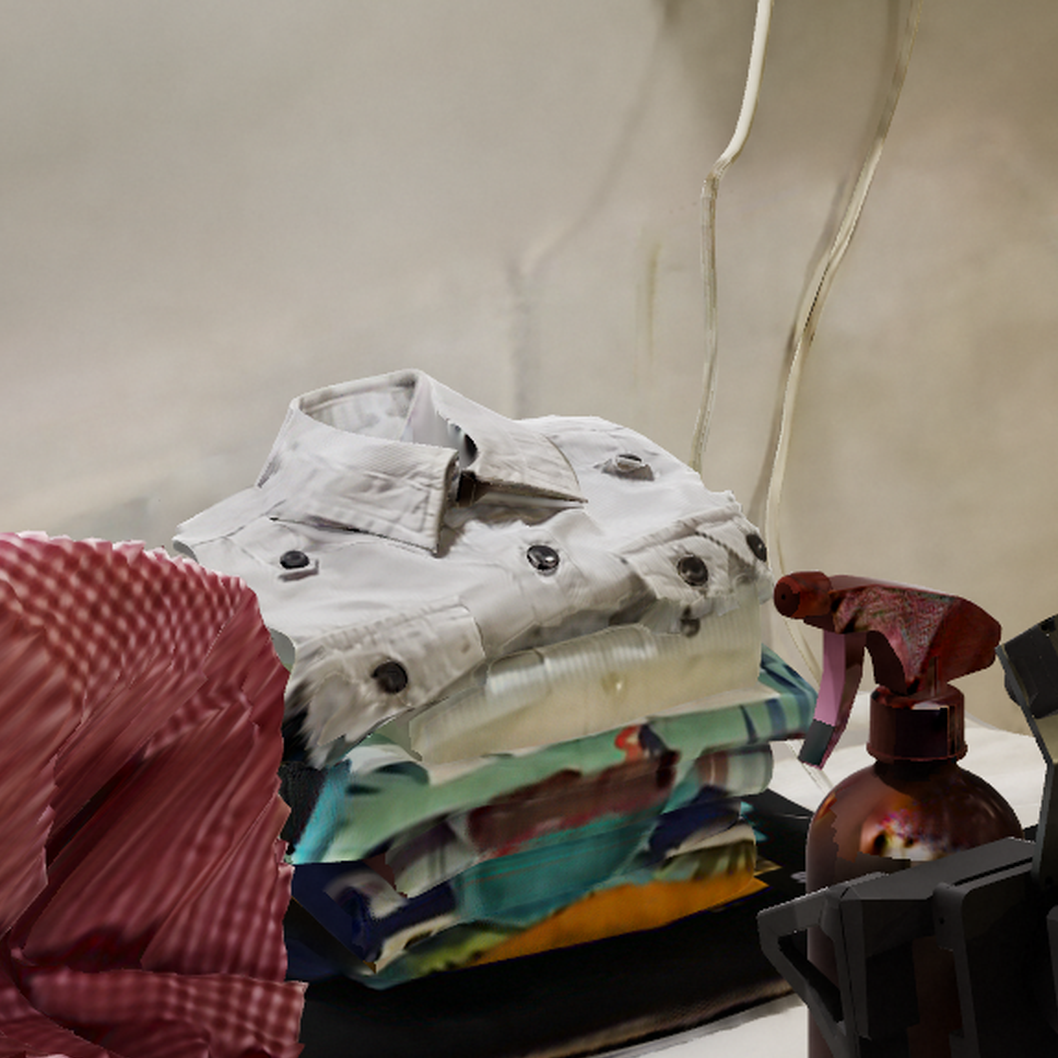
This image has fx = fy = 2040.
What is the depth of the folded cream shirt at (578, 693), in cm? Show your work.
Actual size ≈ 3.9 cm
Edges: (561, 641), (592, 733)
Size in the image = √((592 - 561)² + (733 - 641)²) = 97 px
Distance from the camera = focal length · actual size / size in the image = 2040 · 3.9 / 97 = 82.0 cm
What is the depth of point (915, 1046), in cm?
67.0
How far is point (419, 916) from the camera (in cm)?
79.4
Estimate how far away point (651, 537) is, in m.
0.828
